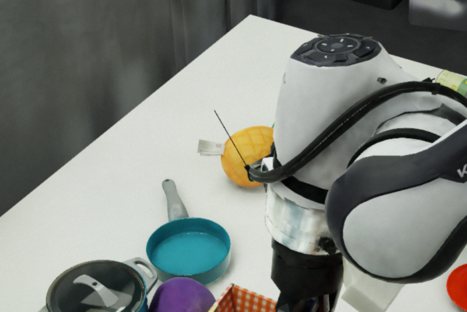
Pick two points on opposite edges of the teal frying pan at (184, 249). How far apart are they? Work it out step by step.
True size ≈ 10.5 cm
Edges: (157, 228), (230, 247)
Size in the image = sqrt((230 - 157)^2 + (247 - 228)^2) = 75 px
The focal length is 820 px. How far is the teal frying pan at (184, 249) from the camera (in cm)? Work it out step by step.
Depth = focal length * true size / size in the image = 820 * 10.5 / 75 = 114.8 cm
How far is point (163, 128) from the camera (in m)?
1.347
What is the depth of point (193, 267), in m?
1.103
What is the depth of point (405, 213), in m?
0.543
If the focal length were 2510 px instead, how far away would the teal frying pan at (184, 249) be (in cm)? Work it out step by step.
Depth = focal length * true size / size in the image = 2510 * 10.5 / 75 = 351.4 cm
